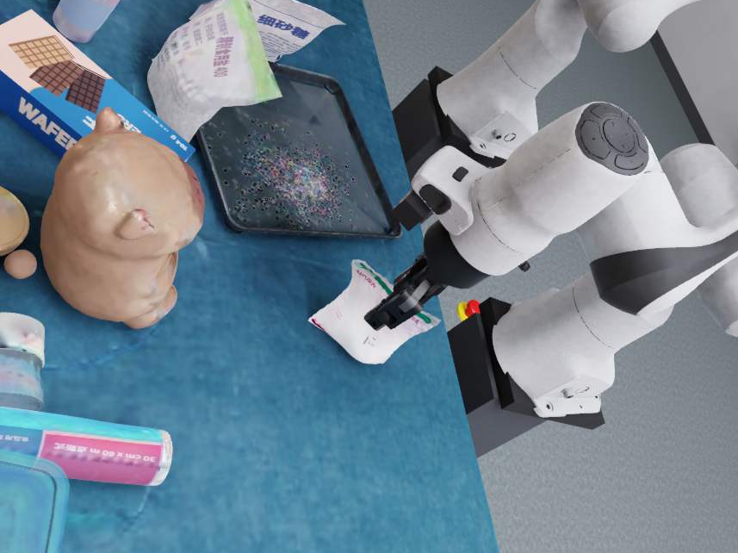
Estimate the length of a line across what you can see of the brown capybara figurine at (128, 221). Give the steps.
True size ≈ 12.2 cm
Edges: (50, 195), (190, 242)
Size in pixels = sqrt((190 - 50)^2 + (242 - 195)^2) = 148 px
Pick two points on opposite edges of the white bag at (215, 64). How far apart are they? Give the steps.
True size ≈ 14.8 cm
Edges: (152, 96), (261, 42)
Size in pixels = sqrt((261 - 152)^2 + (96 - 42)^2) = 122 px
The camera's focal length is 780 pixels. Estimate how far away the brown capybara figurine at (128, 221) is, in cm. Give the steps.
Depth = focal length * true size / size in pixels = 780 * 12.2 / 148 = 64.3 cm
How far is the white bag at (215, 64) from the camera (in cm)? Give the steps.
Depth = focal length * true size / size in pixels = 780 * 14.8 / 122 = 94.6 cm
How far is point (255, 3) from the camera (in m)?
0.97
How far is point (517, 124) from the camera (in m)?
1.37
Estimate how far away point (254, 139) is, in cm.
101.0
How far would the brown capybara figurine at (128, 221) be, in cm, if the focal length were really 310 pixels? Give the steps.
Depth = focal length * true size / size in pixels = 310 * 12.2 / 148 = 25.6 cm
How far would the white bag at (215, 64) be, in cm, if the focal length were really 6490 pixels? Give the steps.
Depth = focal length * true size / size in pixels = 6490 * 14.8 / 122 = 787.3 cm
